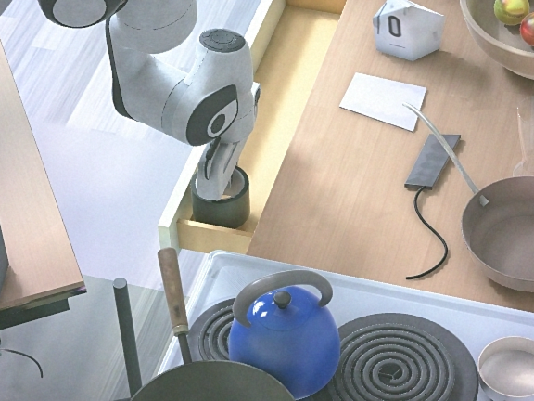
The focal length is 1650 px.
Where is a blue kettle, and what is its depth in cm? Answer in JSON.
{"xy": [320, 344], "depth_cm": 218.3}
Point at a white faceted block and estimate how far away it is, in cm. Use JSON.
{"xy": [410, 24], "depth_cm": 269.0}
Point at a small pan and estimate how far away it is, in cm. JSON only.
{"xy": [522, 380], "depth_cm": 224.9}
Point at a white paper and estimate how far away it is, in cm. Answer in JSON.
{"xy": [362, 98], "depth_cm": 269.2}
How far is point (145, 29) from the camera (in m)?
2.200
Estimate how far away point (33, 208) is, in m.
2.732
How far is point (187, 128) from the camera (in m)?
2.399
